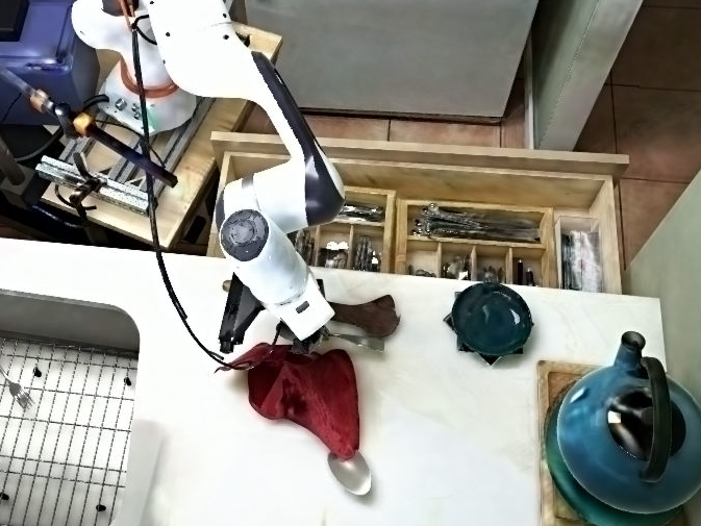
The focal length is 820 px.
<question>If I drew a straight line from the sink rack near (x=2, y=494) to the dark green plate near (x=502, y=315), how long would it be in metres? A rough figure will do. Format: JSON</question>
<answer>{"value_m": 1.0}</answer>
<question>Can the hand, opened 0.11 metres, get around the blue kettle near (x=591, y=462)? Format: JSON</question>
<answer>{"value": false}</answer>
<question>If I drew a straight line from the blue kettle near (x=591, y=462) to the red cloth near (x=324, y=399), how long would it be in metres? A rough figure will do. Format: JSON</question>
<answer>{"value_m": 0.4}</answer>
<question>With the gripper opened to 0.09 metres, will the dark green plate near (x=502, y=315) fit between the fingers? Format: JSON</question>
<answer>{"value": false}</answer>
